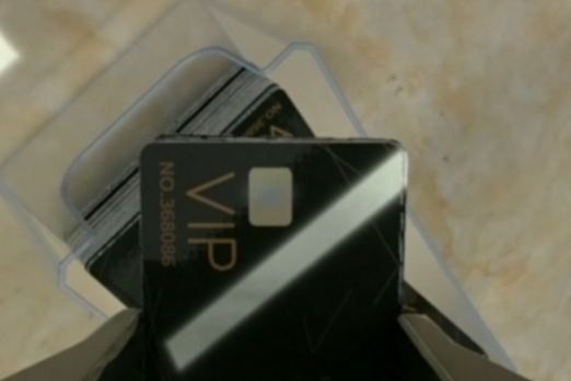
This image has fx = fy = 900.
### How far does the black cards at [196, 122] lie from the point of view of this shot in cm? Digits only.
30.0

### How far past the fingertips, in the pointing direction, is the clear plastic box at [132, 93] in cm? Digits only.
7.8

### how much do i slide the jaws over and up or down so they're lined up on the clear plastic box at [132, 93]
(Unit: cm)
4.2 to the left, 6.2 up

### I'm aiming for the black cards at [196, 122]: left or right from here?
left

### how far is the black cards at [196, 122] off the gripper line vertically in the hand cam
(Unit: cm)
5.2 up

